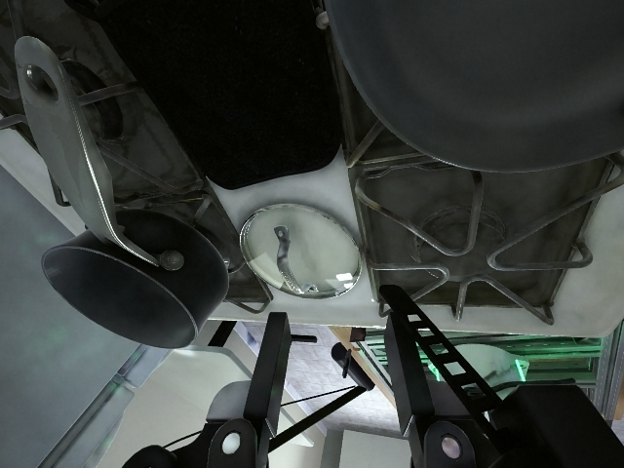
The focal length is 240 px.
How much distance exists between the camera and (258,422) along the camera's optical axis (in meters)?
0.074

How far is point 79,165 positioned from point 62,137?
14mm

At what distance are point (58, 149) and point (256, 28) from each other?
151 mm

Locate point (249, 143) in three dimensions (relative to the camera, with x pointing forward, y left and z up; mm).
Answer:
(247, 59, 89)

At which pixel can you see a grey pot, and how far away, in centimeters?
[137, 260], 24.2 centimeters

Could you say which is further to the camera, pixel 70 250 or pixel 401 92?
pixel 70 250

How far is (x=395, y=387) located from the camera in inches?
3.51

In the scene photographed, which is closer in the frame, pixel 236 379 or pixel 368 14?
pixel 368 14

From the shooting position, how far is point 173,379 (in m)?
1.466

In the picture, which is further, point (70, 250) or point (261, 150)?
point (70, 250)

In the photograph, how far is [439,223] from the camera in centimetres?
25.6

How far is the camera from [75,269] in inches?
12.26

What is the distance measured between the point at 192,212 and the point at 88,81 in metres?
0.170

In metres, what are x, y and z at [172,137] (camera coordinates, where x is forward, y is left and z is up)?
(0.306, 0.161, 0.113)

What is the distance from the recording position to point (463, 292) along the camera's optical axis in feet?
0.847

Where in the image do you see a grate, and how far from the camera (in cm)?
[521,235], 20.0 cm

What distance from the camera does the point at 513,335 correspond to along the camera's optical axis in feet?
1.407

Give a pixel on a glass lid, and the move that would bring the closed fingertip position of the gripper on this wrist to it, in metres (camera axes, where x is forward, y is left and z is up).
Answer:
(284, 253), offset (0.183, 0.042, 0.015)

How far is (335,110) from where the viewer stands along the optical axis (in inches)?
8.04

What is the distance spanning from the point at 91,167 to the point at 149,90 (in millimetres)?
147
